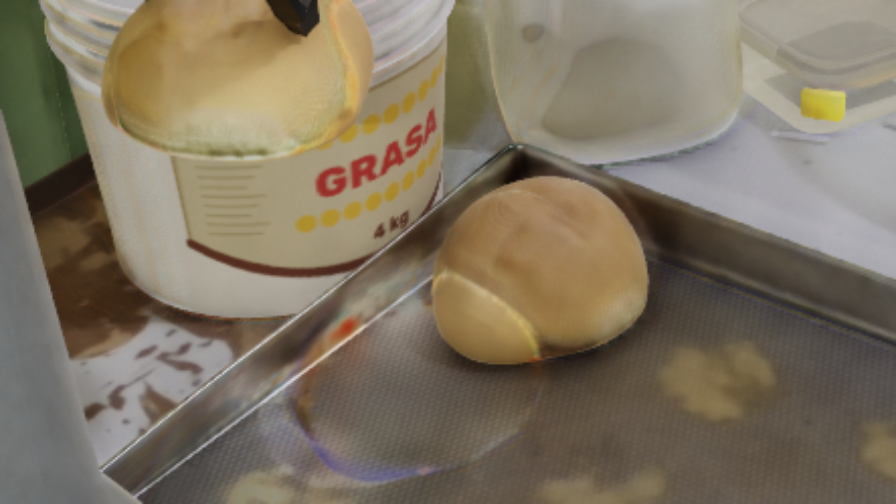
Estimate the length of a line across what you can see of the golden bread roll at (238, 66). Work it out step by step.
Actual size ≈ 11.3 cm
Opposite edges: (109, 49), (369, 85)
Size in pixels = sqrt((369 - 109)^2 + (85 - 49)^2) = 262 px
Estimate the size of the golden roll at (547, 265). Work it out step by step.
Actual size ≈ 10.8 cm
Opposite edges: (432, 289), (641, 247)
Size in pixels = sqrt((641 - 432)^2 + (289 - 247)^2) = 213 px
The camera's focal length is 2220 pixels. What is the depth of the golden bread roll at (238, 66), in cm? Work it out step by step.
Distance from the camera = focal length * actual size / size in pixels = 2220 * 11.3 / 262 = 95.7 cm
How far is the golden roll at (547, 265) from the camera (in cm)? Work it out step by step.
Distance from the camera = focal length * actual size / size in pixels = 2220 * 10.8 / 213 = 112.6 cm
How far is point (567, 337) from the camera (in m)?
1.101
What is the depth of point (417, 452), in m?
1.056
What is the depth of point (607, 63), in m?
1.229
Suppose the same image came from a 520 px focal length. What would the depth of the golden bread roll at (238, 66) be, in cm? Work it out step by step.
Distance from the camera = focal length * actual size / size in pixels = 520 * 11.3 / 262 = 22.4 cm
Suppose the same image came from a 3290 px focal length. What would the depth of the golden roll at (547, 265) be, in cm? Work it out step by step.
Distance from the camera = focal length * actual size / size in pixels = 3290 * 10.8 / 213 = 166.8 cm
